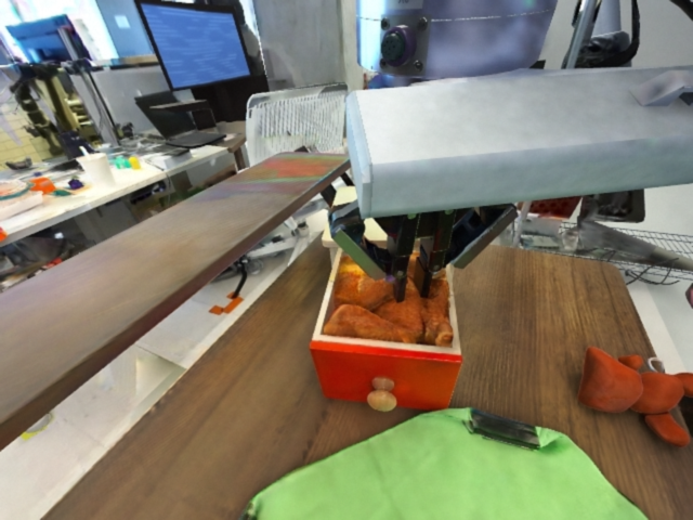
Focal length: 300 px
The surface at (x=434, y=241) lies at roughly nine inches from the camera.
From the lens, the orange plush toy at (x=650, y=395) is about ten inches away.
Seen from the camera, the surface at (x=240, y=436) lies at a depth of eleven inches.
Comparing the surface at (x=158, y=426) and the drawer at (x=429, y=381), the smaller distance from the camera belongs to the drawer at (x=429, y=381).
